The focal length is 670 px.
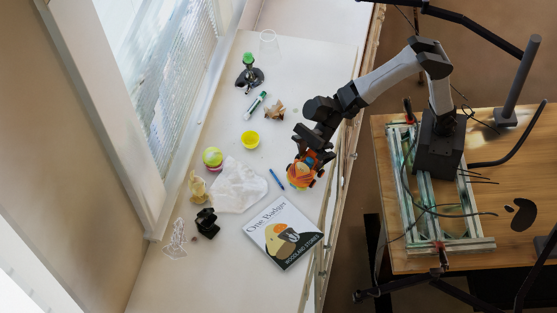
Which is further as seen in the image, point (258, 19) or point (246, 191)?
point (258, 19)

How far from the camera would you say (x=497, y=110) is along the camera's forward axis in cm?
237.3

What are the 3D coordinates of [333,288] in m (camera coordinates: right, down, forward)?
(0.246, 0.587, 3.002)

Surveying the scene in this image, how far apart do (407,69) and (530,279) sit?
695 millimetres

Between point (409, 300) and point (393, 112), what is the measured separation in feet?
3.352

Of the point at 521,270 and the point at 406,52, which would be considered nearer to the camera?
the point at 406,52

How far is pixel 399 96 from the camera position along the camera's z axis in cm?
355.7

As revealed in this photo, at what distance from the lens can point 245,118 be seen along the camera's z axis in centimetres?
218.9

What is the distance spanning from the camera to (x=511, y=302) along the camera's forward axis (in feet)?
8.809

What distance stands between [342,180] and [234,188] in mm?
1078

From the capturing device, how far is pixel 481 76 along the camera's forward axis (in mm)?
3604

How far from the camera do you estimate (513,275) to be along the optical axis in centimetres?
273.1

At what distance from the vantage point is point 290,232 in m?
1.952

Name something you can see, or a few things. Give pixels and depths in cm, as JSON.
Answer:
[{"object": "orange toy car", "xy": [298, 171], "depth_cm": 197.2}, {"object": "tennis ball", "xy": [213, 160], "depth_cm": 203.4}, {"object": "black clamp", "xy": [206, 229], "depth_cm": 194.5}, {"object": "white crumpled sheet", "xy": [243, 188], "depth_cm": 203.7}, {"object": "book", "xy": [282, 242], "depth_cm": 193.7}, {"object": "clear plastic bag", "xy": [171, 249], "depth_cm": 189.7}]

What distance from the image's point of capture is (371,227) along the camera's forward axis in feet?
9.999

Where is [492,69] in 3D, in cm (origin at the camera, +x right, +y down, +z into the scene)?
(115.0, -46.6, 362.4)

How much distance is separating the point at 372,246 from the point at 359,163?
52.2cm
